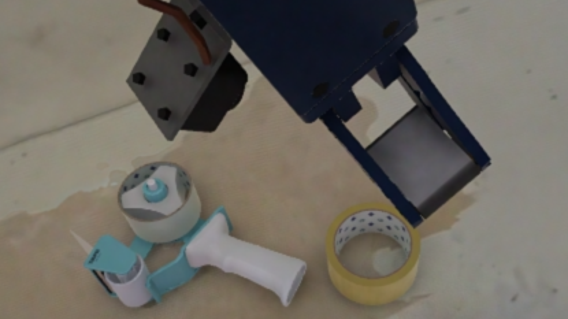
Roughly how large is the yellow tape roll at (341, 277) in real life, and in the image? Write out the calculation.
True span: about 10.4 cm
Opposite edges: (372, 202), (372, 304)
Apparent span = 304 - 202 = 102 px
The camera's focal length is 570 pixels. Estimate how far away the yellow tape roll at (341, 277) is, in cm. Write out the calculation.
Depth = focal length * true span / apparent span = 570 * 10.4 / 102 = 58.1 cm
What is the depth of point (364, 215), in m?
0.602
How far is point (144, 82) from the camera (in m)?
0.171
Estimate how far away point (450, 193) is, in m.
0.174
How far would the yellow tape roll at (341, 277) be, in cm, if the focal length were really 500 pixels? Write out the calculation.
Depth = focal length * true span / apparent span = 500 * 10.4 / 102 = 51.0 cm
